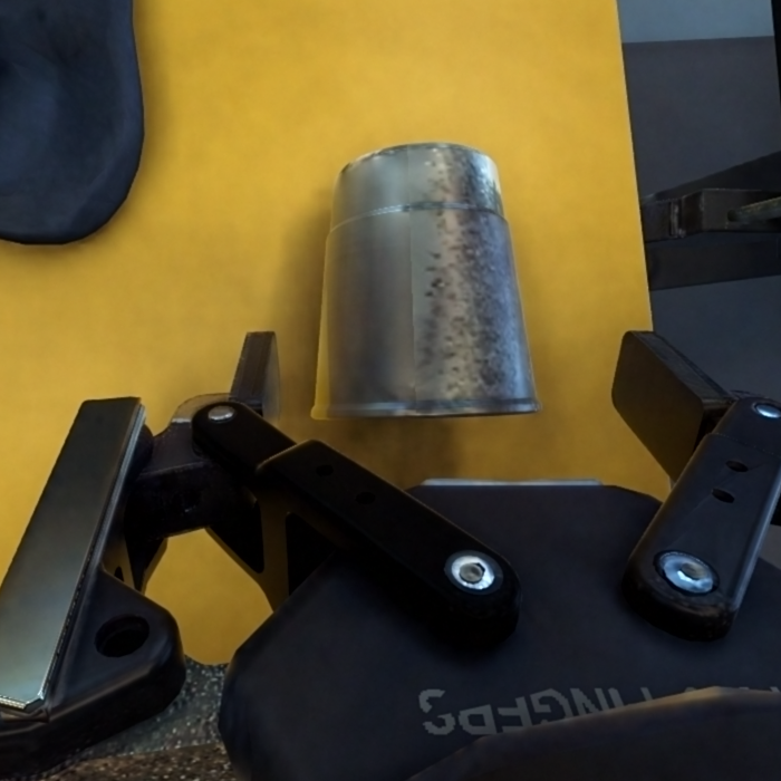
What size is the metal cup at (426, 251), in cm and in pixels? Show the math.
Real size ≈ 7.1 cm
Edge pixels: (426, 143), (426, 418)
Size in the image = 418 - 143 = 275 px
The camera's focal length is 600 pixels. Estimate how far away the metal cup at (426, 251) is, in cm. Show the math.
Distance from the camera = focal length · real size / size in the image = 600 · 7.1 / 275 = 15.5 cm
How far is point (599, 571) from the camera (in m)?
0.079
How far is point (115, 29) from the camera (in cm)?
17.3
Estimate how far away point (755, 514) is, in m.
0.081
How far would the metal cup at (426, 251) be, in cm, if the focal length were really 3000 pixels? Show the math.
Distance from the camera = focal length · real size / size in the image = 3000 · 7.1 / 275 = 77.5 cm
